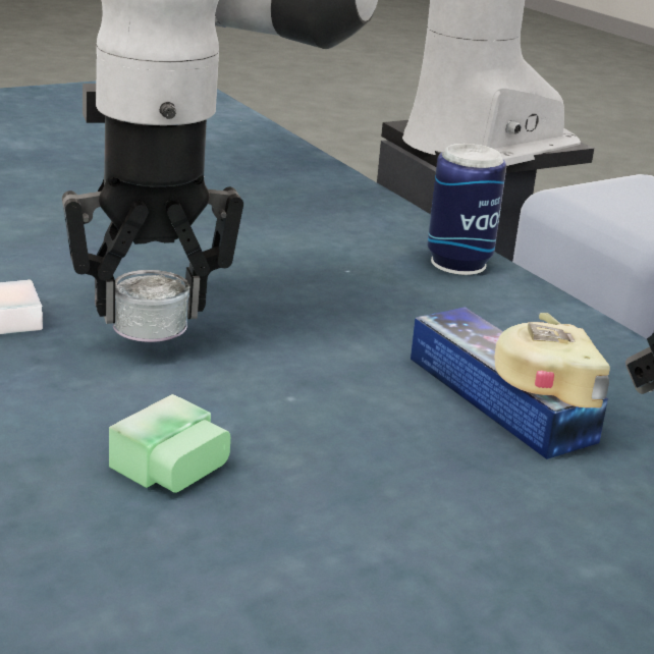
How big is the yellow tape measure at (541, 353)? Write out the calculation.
Real span ≈ 8.1 cm
Edge pixels: (497, 340), (608, 374)
Apparent span = √((608 − 497)² + (374 − 340)²) = 116 px
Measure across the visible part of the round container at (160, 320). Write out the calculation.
Real span ≈ 5.6 cm
Edge pixels: (115, 321), (187, 320)
Apparent span = √((187 − 115)² + (321 − 320)²) = 72 px
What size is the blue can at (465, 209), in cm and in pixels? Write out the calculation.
Real span ≈ 12.5 cm
Edge pixels: (457, 273), (474, 143)
Apparent span = √((474 − 457)² + (273 − 143)²) = 131 px
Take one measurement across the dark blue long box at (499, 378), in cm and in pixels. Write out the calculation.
Real span ≈ 17.1 cm
Edge pixels: (414, 324), (598, 442)
Apparent span = √((598 − 414)² + (442 − 324)²) = 219 px
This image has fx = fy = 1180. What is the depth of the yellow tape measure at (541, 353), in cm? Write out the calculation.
Depth = focal length × real span ÷ apparent span = 1180 × 8.1 ÷ 116 = 82.4 cm
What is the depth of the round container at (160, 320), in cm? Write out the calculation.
Depth = focal length × real span ÷ apparent span = 1180 × 5.6 ÷ 72 = 91.8 cm
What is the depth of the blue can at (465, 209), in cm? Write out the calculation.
Depth = focal length × real span ÷ apparent span = 1180 × 12.5 ÷ 131 = 112.6 cm
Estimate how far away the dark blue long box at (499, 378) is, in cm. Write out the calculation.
Depth = focal length × real span ÷ apparent span = 1180 × 17.1 ÷ 219 = 92.1 cm
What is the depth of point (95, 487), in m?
0.771
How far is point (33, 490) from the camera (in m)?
0.764
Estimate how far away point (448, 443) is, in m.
0.845
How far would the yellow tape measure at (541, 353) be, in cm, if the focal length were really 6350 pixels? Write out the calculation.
Depth = focal length × real span ÷ apparent span = 6350 × 8.1 ÷ 116 = 443.4 cm
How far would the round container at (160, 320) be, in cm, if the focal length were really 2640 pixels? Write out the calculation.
Depth = focal length × real span ÷ apparent span = 2640 × 5.6 ÷ 72 = 205.3 cm
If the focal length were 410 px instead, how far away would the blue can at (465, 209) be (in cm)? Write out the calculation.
Depth = focal length × real span ÷ apparent span = 410 × 12.5 ÷ 131 = 39.1 cm
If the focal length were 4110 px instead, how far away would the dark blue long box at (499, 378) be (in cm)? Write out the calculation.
Depth = focal length × real span ÷ apparent span = 4110 × 17.1 ÷ 219 = 320.9 cm
